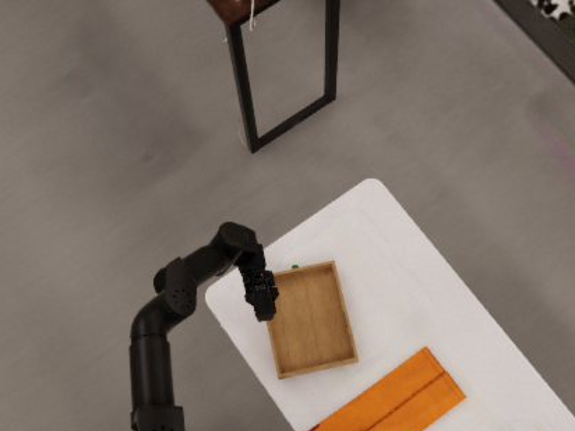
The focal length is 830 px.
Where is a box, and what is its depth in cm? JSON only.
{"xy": [302, 303], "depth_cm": 223.8}
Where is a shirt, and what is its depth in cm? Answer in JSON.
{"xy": [415, 392], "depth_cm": 214.7}
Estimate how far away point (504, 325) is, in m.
2.96
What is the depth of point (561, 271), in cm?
302.3
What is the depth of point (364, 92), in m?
3.31
